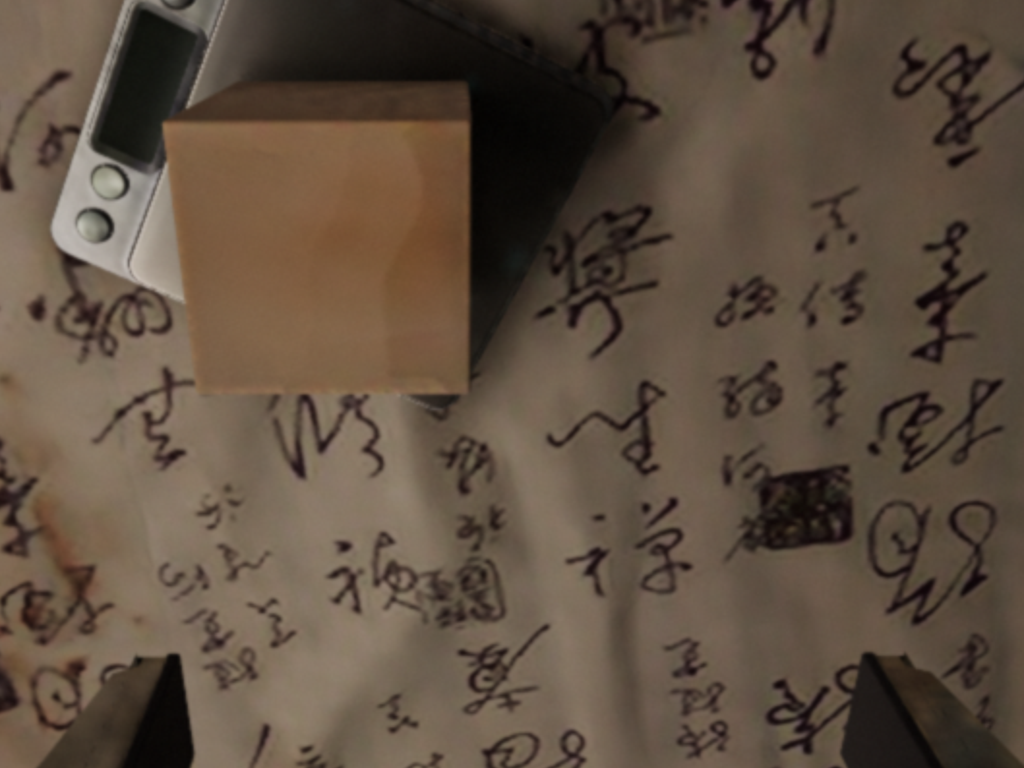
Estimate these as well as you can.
- In the real world, how wide is the light wooden block?
- around 5.9 cm
- please estimate depth for the light wooden block
- around 17.1 cm
